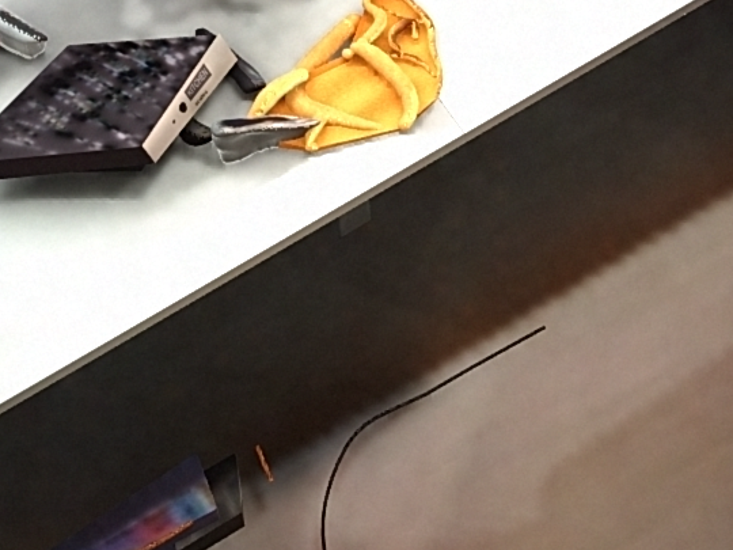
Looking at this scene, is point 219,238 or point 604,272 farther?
point 604,272

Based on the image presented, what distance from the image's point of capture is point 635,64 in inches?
165.15

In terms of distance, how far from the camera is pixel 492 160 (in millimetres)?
4140

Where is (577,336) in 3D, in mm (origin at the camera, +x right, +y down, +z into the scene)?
(286, 83, 4027)

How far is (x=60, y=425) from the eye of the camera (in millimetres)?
3997

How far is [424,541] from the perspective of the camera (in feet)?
12.84

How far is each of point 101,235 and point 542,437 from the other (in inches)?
35.47

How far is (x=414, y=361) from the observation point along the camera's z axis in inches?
158.23

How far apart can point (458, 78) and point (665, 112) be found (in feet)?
2.85

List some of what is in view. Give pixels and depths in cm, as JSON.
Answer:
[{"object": "orange cloth", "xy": [405, 75], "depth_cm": 332.4}, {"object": "flat box", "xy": [126, 95], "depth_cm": 327.1}]

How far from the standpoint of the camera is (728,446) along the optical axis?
12.976ft

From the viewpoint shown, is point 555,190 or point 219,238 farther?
point 555,190

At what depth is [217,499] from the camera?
3888 mm

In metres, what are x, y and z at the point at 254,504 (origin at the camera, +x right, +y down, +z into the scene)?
(-0.149, 0.304, 3.942)

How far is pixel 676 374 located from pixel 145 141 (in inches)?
41.70

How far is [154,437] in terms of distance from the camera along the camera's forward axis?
3.99 m

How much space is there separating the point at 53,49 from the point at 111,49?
3.54 inches
